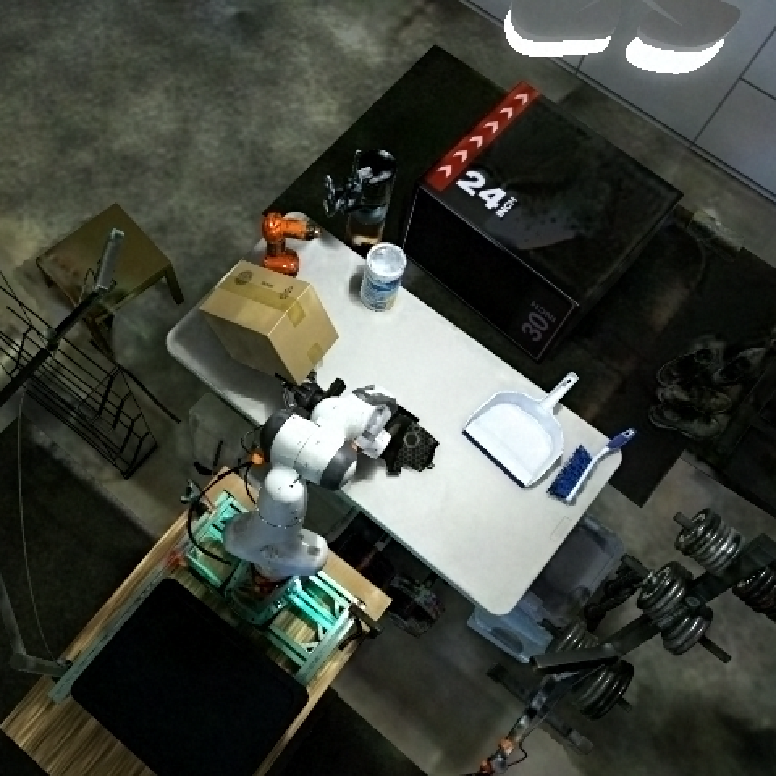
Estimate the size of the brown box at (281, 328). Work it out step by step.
Real size ~ 34.0 cm
Edge pixels: (223, 281), (319, 359)
Size in pixels = sqrt((319 - 223)**2 + (359 - 281)**2) = 124 px
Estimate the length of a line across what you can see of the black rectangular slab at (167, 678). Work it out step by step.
Real size ~ 47.3 cm
Edge pixels: (114, 634), (265, 759)
Size in pixels = sqrt((265 - 114)**2 + (759 - 634)**2) = 196 px
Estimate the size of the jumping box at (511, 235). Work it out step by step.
Real size ~ 79.4 cm
Edge pixels: (460, 300), (596, 132)
Size in pixels = sqrt((596 - 460)**2 + (300 - 132)**2) = 216 px
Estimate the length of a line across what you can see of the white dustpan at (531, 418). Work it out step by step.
Real size ~ 34.1 cm
Edge pixels: (490, 460), (576, 375)
Size in pixels = sqrt((576 - 490)**2 + (460 - 375)**2) = 121 px
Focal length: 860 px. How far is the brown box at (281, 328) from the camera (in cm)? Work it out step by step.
Depth = focal length * real size / size in pixels = 860 * 34.0 / 124 = 235.8 cm
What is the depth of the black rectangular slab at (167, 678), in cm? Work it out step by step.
Depth = focal length * real size / size in pixels = 860 * 47.3 / 196 = 207.5 cm
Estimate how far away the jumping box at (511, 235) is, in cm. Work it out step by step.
Depth = focal length * real size / size in pixels = 860 * 79.4 / 216 = 316.1 cm
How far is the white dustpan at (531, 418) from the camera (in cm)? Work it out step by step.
Depth = focal length * real size / size in pixels = 860 * 34.1 / 121 = 242.4 cm
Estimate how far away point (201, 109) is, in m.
3.856
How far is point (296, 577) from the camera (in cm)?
226.9
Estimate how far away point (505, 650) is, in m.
3.015
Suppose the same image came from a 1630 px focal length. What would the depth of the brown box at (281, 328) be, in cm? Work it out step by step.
Depth = focal length * real size / size in pixels = 1630 * 34.0 / 124 = 446.9 cm
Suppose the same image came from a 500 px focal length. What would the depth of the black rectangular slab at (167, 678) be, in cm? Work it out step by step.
Depth = focal length * real size / size in pixels = 500 * 47.3 / 196 = 120.7 cm
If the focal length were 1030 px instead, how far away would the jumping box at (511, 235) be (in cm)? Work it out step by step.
Depth = focal length * real size / size in pixels = 1030 * 79.4 / 216 = 378.6 cm
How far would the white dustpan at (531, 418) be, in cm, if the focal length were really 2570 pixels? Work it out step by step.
Depth = focal length * real size / size in pixels = 2570 * 34.1 / 121 = 724.3 cm
